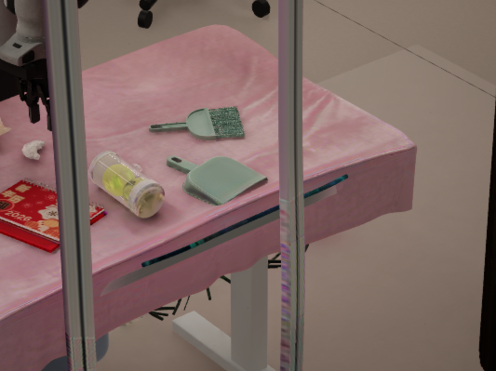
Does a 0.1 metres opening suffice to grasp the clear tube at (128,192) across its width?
yes
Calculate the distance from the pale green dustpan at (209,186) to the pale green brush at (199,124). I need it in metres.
The pale green dustpan at (209,186) and the pale green brush at (199,124) are 0.28 metres apart.
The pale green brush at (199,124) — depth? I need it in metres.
The pale green brush at (199,124) is at a depth of 4.50 metres.
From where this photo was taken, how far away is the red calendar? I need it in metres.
Measured from the camera, the red calendar is 4.21 metres away.
